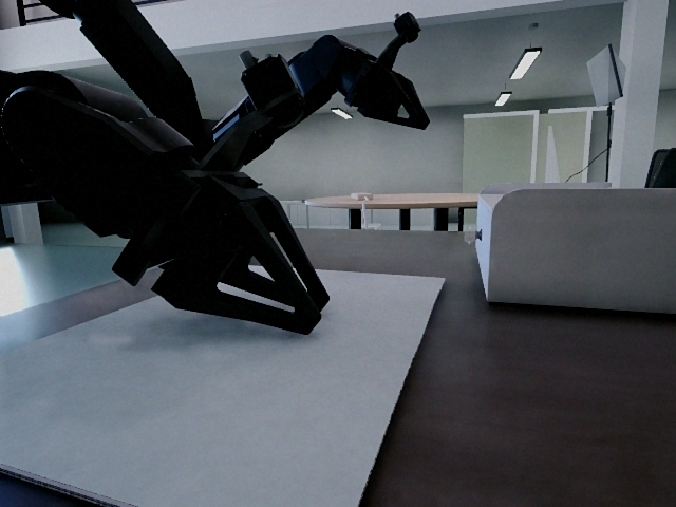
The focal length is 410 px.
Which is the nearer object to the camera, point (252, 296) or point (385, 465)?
point (385, 465)

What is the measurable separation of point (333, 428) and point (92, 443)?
0.083 meters

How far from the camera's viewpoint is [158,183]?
223 mm

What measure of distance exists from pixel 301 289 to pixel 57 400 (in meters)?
0.119

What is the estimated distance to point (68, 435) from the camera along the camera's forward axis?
5.76 inches

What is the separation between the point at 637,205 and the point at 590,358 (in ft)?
0.373

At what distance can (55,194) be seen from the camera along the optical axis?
8.57 inches

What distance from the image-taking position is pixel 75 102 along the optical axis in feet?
0.688

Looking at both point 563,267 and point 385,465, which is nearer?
point 385,465

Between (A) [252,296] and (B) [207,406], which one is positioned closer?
(B) [207,406]

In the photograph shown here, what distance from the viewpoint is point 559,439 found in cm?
14.5

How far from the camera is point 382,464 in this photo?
13.4 centimetres

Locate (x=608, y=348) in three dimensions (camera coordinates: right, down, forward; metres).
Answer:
(0.146, 0.051, 0.221)

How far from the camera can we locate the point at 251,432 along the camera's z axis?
0.480 ft

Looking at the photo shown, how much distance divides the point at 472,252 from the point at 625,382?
32.4cm

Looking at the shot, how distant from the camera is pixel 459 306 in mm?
295

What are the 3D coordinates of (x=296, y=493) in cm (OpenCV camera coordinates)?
(-1.2, 6.9, 11.8)

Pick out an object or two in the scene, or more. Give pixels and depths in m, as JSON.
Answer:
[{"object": "white drawer box", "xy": [545, 240], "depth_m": 0.276}]
